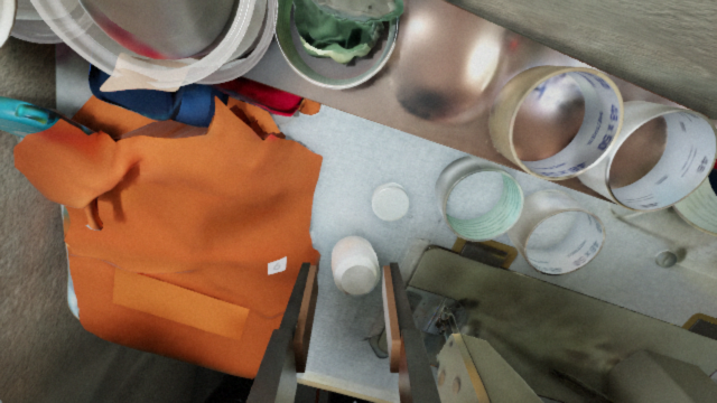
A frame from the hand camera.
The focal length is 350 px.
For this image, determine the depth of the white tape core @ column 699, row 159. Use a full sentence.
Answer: The white tape core @ column 699, row 159 has a depth from the camera of 27.8 centimeters.
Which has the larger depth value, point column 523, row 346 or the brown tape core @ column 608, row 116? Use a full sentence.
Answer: Comparing how far point column 523, row 346 and the brown tape core @ column 608, row 116 are from the camera, the farther is point column 523, row 346.
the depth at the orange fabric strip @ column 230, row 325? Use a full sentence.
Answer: The z-distance from the camera to the orange fabric strip @ column 230, row 325 is 46.0 centimeters.
